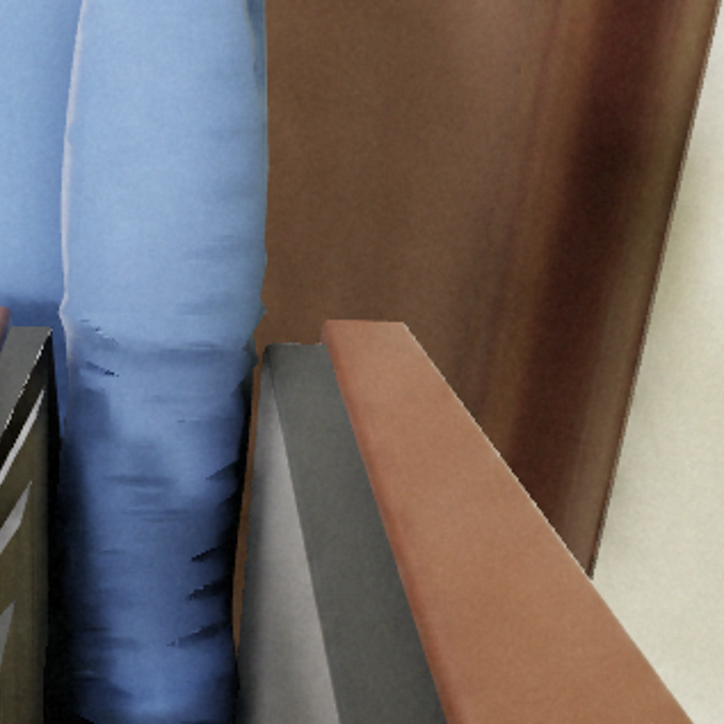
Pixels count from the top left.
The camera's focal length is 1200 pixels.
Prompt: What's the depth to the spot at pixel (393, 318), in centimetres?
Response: It's about 23.3 cm away.

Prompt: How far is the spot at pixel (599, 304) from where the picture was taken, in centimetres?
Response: 22.3 cm.

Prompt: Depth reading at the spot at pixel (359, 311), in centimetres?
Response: It's roughly 23.2 cm from the lens.

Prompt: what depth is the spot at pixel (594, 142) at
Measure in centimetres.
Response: The depth is 22.7 cm.

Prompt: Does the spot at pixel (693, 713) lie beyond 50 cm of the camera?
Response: Nope

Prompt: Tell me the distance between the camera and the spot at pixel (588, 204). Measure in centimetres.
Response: Roughly 22.7 cm from the viewpoint.

